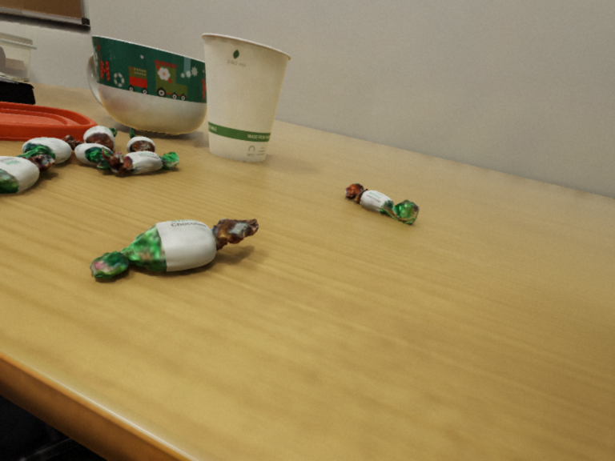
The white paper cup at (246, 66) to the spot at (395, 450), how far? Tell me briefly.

Around 28.8 centimetres.

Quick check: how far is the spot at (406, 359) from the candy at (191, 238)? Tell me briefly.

Just about 8.7 centimetres.

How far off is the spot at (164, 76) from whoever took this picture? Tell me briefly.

About 29.8 centimetres.

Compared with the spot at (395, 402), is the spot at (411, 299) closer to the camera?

no

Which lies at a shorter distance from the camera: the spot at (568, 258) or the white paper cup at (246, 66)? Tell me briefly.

The spot at (568, 258), it seems.

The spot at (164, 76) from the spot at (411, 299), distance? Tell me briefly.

Approximately 32.3 centimetres.

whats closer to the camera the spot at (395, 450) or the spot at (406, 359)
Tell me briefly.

Should be the spot at (395, 450).

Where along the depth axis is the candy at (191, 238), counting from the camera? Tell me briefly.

It's roughly 10.9 centimetres from the lens.

